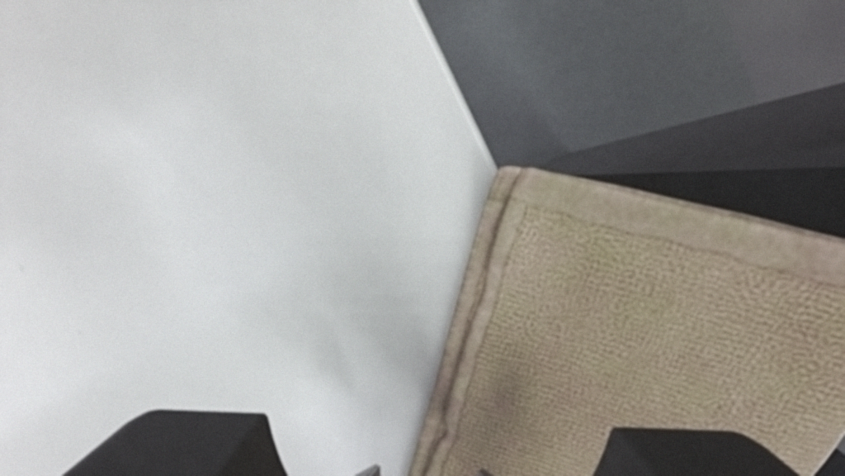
Q: Along the direction of approach, how far does the surface at column 533, row 274 lie ahead of the tips?
A: I'd say 1.9 centimetres.
Q: the surface at column 566, row 375 or the surface at column 762, row 205 closer to fingers
A: Nearer: the surface at column 566, row 375
Q: In the wrist camera image, what side-to-side and up-down translation aligns the tool tip with the surface at column 533, row 274?
A: Correction is 4.5 centimetres to the right and 8.6 centimetres up.
